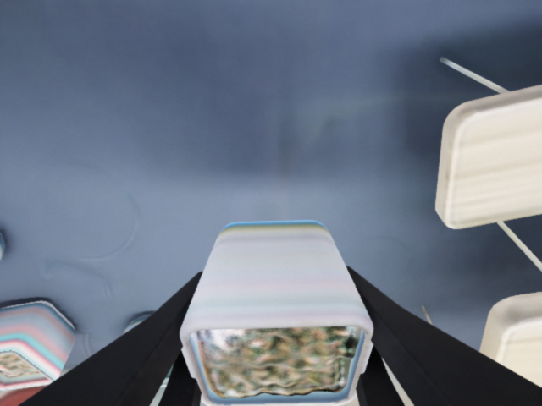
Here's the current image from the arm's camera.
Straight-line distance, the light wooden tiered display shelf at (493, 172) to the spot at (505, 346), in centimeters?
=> Close to 6.4 centimeters.
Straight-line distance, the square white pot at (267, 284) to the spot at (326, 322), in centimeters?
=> Close to 1.8 centimeters.
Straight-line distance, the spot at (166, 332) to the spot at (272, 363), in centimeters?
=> Close to 3.7 centimeters.
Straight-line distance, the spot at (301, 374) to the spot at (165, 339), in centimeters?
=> Close to 5.0 centimeters.
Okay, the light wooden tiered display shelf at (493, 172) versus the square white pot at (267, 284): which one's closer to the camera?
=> Looks like the square white pot.
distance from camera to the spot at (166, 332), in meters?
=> Around 0.070 meters.
